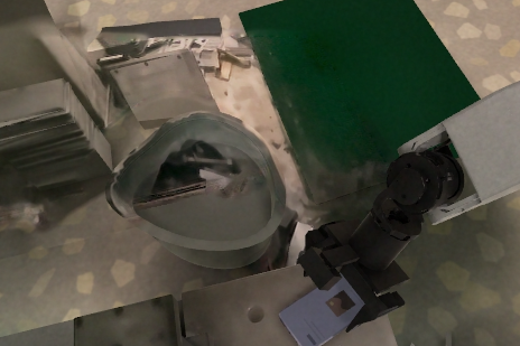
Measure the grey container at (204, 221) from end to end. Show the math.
Actual span ≈ 39.2 cm
Edge pixels: (164, 246), (249, 126)
Apparent span = √((249 − 164)² + (246 − 126)²) = 147 px
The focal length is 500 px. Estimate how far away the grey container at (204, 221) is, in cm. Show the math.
Distance = focal length × actual span ÷ apparent span = 500 × 39.2 ÷ 147 = 133.3 cm
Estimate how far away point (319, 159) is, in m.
1.729
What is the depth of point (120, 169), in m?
1.335
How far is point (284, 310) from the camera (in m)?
0.685
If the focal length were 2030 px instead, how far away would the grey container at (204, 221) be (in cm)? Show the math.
Distance = focal length × actual span ÷ apparent span = 2030 × 39.2 ÷ 147 = 541.3 cm
